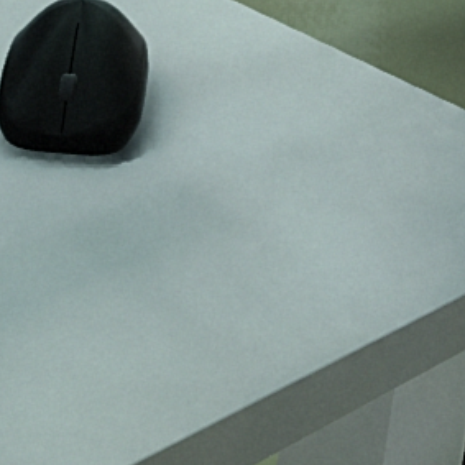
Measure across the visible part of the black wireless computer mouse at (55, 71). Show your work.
True size ≈ 5.5 cm
Edges: (3, 66), (147, 82)
Size in the image = sqrt((147 - 3)^2 + (82 - 66)^2) = 145 px
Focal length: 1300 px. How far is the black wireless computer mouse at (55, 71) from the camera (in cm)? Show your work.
Distance from the camera = focal length * true size / size in the image = 1300 * 5.5 / 145 = 49.3 cm
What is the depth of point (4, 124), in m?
0.48
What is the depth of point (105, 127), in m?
0.47
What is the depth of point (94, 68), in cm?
48.4
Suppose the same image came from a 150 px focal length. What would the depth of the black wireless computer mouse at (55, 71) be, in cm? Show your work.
Distance from the camera = focal length * true size / size in the image = 150 * 5.5 / 145 = 5.7 cm
